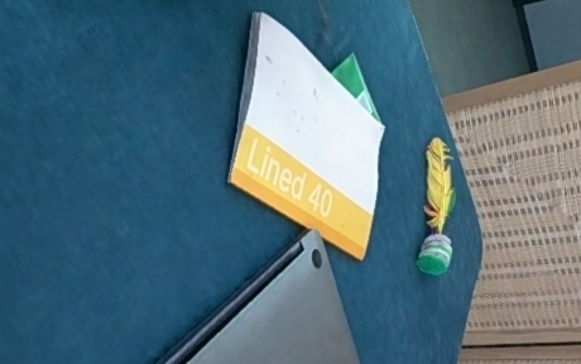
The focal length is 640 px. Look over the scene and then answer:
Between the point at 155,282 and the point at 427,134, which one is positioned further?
the point at 427,134

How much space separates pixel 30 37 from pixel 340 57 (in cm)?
35.4

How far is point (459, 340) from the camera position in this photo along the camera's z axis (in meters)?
0.844

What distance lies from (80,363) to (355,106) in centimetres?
36.2

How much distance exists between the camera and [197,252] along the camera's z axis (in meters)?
0.436

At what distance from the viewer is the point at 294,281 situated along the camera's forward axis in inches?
19.64

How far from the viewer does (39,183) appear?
0.347 meters

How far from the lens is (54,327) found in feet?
1.125

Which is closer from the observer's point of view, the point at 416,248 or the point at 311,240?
the point at 311,240

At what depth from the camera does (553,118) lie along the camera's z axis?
104.7 centimetres

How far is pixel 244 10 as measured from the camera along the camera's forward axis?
520 millimetres

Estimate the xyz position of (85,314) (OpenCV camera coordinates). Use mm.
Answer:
(-103, 69, 359)

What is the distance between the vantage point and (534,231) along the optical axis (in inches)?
42.87

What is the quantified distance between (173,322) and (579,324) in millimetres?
912

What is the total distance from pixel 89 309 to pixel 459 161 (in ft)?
2.313

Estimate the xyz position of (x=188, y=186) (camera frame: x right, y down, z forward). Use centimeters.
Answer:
(-6.3, 0.3, 43.8)
